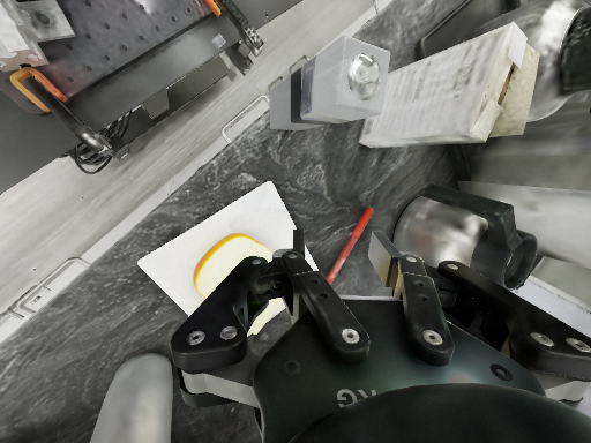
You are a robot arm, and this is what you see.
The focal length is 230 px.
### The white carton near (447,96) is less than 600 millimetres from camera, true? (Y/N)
Y

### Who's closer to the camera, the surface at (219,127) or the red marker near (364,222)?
the red marker near (364,222)

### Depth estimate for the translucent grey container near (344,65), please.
approx. 159 millimetres

